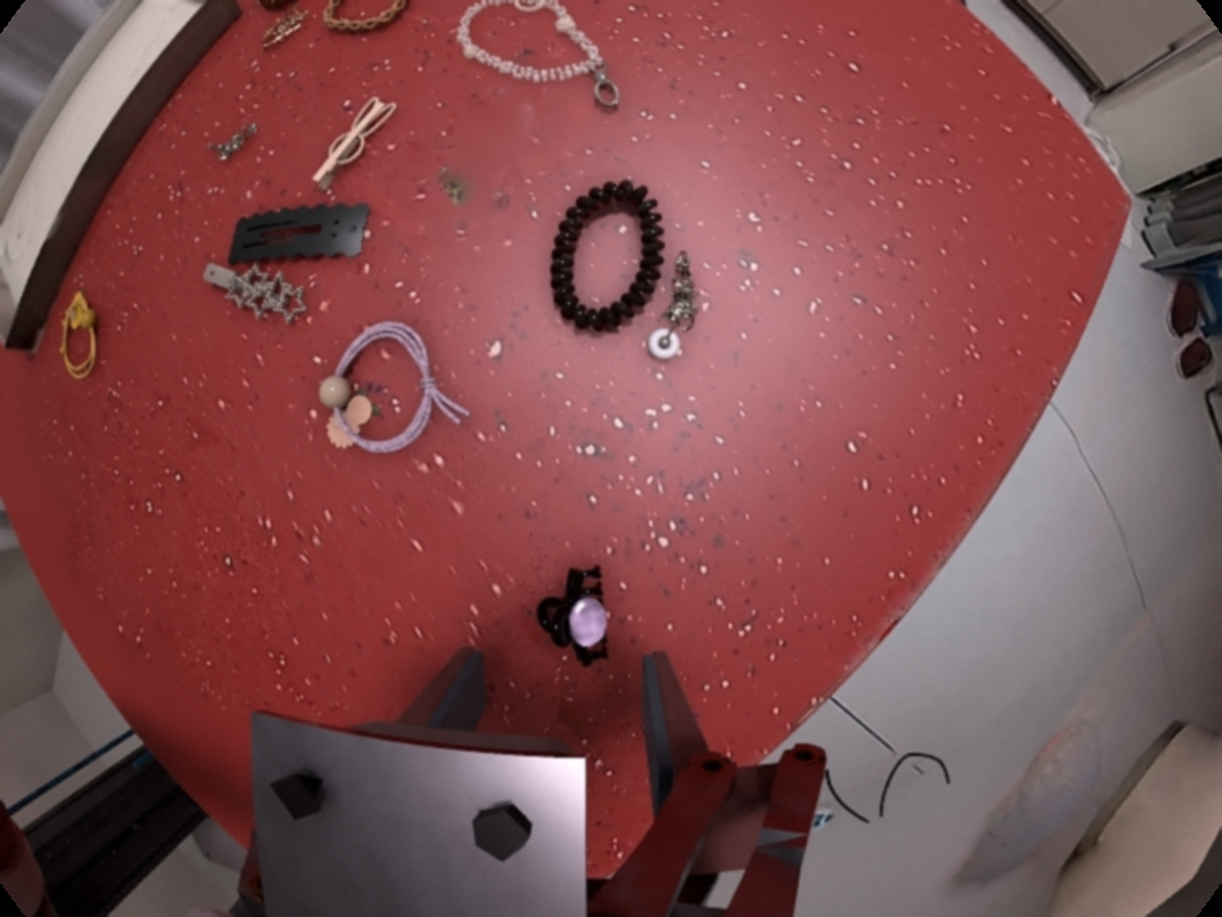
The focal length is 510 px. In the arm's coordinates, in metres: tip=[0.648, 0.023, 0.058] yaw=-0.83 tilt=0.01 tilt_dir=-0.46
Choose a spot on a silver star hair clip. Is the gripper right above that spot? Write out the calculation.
Silver star hair clip: pixel (217, 277)
Going straight down, the gripper lands at: (571, 633)
Gap right in the picture ≈ -0.184 m
Gap up in the picture ≈ 0.159 m
Picture right, in the arm's axes = (cos(yaw), sin(yaw)) = (cos(-0.83), sin(-0.83)) = (0.675, -0.738)
Picture up, in the arm's axes = (-sin(yaw), cos(yaw)) = (0.738, 0.675)
Move = gap right × picture right + gap up × picture up = -0.184 × (0.675, -0.738) + 0.159 × (0.738, 0.675) = (-0.007, 0.243) m
New position = tip + move = (0.648, 0.023) + (-0.007, 0.243) = (0.641, 0.266) m
Length of the move = √((-0.007)² + 0.243²) = 0.243 m
Lined up (within 0.02 m)? 0.243 ≥ 0.02, so no
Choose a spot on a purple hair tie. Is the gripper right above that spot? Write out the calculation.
Purple hair tie: pixel (331, 387)
Going straight down, the gripper lands at: (571, 633)
Gap right in the picture ≈ -0.101 m
Gap up in the picture ≈ 0.097 m
Picture right, in the arm's axes = (cos(yaw), sin(yaw)) = (cos(-0.83), sin(-0.83)) = (0.675, -0.738)
Picture up, in the arm's axes = (-sin(yaw), cos(yaw)) = (0.738, 0.675)
Move = gap right × picture right + gap up × picture up = -0.101 × (0.675, -0.738) + 0.097 × (0.738, 0.675) = (0.003, 0.140) m
New position = tip + move = (0.648, 0.023) + (0.003, 0.140) = (0.651, 0.163) m
Length of the move = √(0.003² + 0.140²) = 0.140 m
Lined up (within 0.02 m)? 0.140 ≥ 0.02, so no
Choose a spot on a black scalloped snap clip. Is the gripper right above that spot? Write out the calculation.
Black scalloped snap clip: pixel (339, 214)
Going straight down, the gripper lands at: (571, 633)
Gap right in the picture ≈ -0.111 m
Gap up in the picture ≈ 0.182 m
Picture right, in the arm's axes = (cos(yaw), sin(yaw)) = (cos(-0.83), sin(-0.83)) = (0.675, -0.738)
Picture up, in the arm's axes = (-sin(yaw), cos(yaw)) = (0.738, 0.675)
Move = gap right × picture right + gap up × picture up = -0.111 × (0.675, -0.738) + 0.182 × (0.738, 0.675) = (0.059, 0.205) m
New position = tip + move = (0.648, 0.023) + (0.059, 0.205) = (0.707, 0.228) m
Length of the move = √(0.059² + 0.205²) = 0.213 m
Lined up (within 0.02 m)? 0.213 ≥ 0.02, so no
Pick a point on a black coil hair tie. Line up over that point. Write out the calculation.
Black coil hair tie: pixel (559, 279)
Going straight down, the gripper lands at: (571, 633)
Gap right in the picture ≈ -0.005 m
Gap up in the picture ≈ 0.139 m
Picture right, in the arm's axes = (cos(yaw), sin(yaw)) = (cos(-0.83), sin(-0.83)) = (0.675, -0.738)
Picture up, in the arm's axes = (-sin(yaw), cos(yaw)) = (0.738, 0.675)
Move = gap right × picture right + gap up × picture up = -0.005 × (0.675, -0.738) + 0.139 × (0.738, 0.675) = (0.099, 0.098) m
New position = tip + move = (0.648, 0.023) + (0.099, 0.098) = (0.747, 0.121) m
Length of the move = √(0.099² + 0.098²) = 0.139 m
Lined up before moving (within 0.02 m)? 0.139 ≥ 0.02, so no
